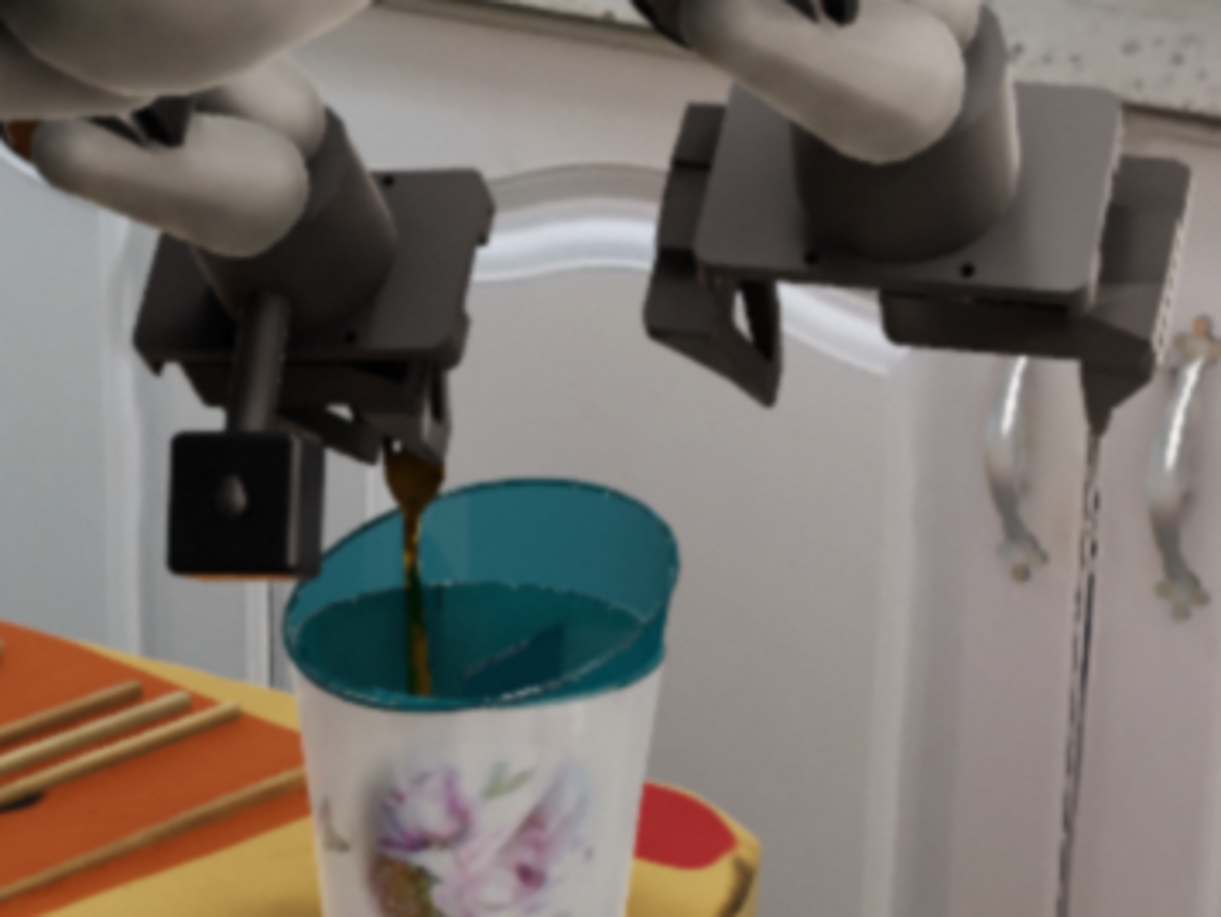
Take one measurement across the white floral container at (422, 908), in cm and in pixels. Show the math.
True size ≈ 11.0 cm
Edge pixels: (298, 715), (645, 770)
Size in the image = sqrt((645 - 298)^2 + (770 - 715)^2) = 351 px
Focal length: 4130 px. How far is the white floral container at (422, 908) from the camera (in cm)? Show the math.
Depth = focal length * true size / size in the image = 4130 * 11.0 / 351 = 129.4 cm
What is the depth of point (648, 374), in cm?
176.2
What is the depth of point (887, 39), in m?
0.985
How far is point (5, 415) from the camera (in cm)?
202.3
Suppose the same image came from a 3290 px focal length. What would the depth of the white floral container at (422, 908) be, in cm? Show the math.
Depth = focal length * true size / size in the image = 3290 * 11.0 / 351 = 103.1 cm
